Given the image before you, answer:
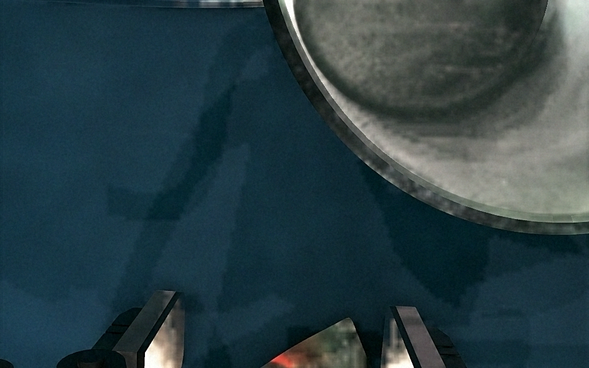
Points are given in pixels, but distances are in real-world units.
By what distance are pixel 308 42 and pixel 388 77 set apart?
21 mm

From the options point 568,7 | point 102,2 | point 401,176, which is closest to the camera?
point 401,176

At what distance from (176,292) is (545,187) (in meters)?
0.099

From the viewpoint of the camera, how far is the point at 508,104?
12.6 cm

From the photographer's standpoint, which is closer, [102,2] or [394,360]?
[102,2]

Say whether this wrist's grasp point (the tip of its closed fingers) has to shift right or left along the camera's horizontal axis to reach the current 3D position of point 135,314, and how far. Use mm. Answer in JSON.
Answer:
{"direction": "left", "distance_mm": 36}

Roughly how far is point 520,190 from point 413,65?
0.244 ft

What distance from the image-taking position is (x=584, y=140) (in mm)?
88

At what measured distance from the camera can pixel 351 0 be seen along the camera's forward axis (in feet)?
0.456

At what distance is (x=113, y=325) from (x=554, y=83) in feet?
0.359

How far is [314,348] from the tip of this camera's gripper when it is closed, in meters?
0.010

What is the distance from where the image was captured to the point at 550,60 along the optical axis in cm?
12.7

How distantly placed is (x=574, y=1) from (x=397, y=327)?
0.266ft

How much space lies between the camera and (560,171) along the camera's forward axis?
8.0 centimetres

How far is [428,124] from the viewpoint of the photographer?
0.432 ft

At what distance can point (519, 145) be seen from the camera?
9.7 cm

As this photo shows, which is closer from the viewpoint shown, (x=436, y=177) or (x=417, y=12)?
(x=436, y=177)

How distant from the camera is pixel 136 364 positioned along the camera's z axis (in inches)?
4.58

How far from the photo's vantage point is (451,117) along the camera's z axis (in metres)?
0.138

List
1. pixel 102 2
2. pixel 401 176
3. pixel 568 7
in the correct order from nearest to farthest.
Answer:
pixel 401 176 < pixel 102 2 < pixel 568 7

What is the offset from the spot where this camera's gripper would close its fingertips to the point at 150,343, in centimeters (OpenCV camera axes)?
(-2.6, -0.7, -3.1)

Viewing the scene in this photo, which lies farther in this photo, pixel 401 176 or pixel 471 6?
pixel 471 6

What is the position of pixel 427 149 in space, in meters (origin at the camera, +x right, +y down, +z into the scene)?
(0.022, -0.006, 0.097)

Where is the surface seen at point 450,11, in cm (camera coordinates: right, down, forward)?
(3.7, -4.1, 13.9)

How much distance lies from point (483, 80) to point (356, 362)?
7.6cm

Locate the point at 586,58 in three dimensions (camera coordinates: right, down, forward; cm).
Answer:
(5.5, -2.4, 11.1)
